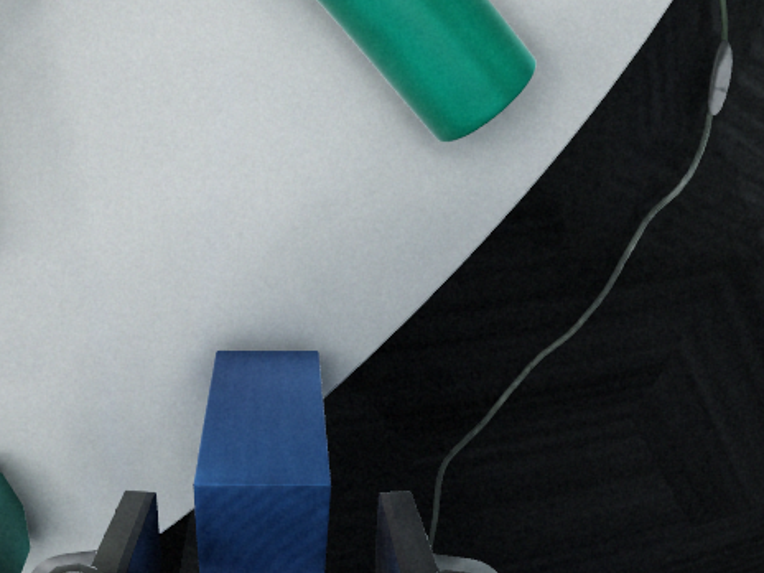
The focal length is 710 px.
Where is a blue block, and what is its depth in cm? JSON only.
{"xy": [264, 410], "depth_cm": 16.9}
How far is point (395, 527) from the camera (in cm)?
13.2
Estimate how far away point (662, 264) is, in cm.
94.3
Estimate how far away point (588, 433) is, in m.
1.03
